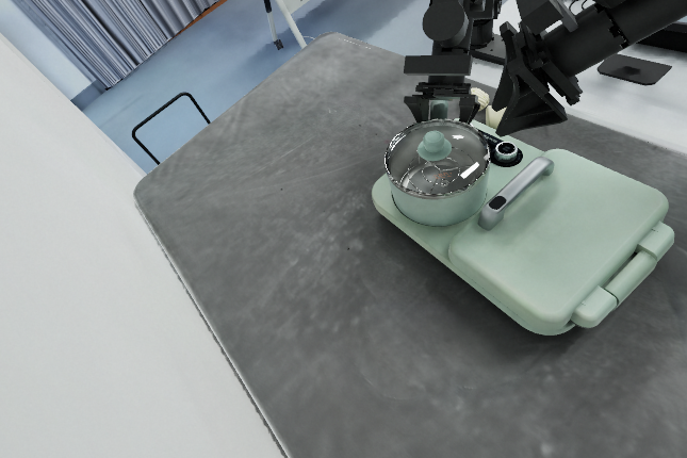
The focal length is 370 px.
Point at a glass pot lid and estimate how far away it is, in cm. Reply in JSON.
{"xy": [428, 158], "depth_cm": 56.9}
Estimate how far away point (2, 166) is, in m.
0.459
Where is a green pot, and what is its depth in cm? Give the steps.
Location: (463, 207)
Endpoints: (394, 199), (485, 194)
Size in pixels = sqrt((485 - 394)^2 + (199 - 194)^2) = 91 px
Real size: about 13.9 cm
Depth = focal length * real size / size in pixels = 370 * 13.9 / 91 = 56.5 cm
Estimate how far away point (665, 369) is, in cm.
46.1
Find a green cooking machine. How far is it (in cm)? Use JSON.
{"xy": [556, 223], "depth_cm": 52.0}
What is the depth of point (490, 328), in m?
0.549
